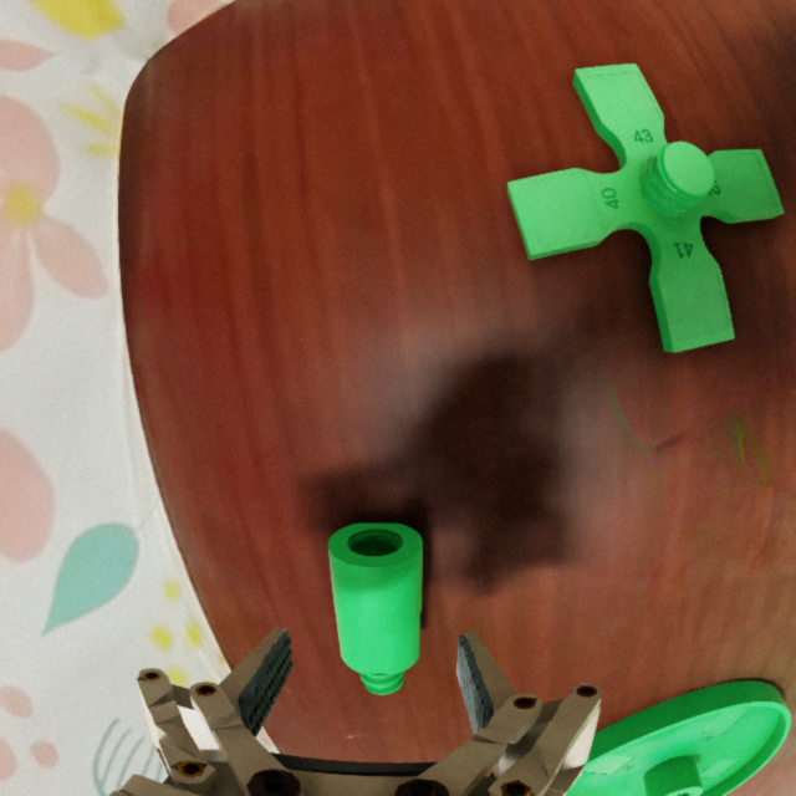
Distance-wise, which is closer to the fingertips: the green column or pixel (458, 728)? It would be the green column.
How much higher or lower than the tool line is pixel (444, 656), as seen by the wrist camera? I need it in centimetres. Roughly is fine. Roughly 3 centimeters down.
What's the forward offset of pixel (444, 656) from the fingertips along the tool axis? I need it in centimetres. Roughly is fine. Still 5 centimeters.
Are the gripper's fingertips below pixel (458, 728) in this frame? No.
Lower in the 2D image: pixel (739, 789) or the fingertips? In the 2D image, pixel (739, 789) appears lower than the fingertips.
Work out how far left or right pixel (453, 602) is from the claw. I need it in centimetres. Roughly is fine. For pixel (453, 602): 4 centimeters to the right.
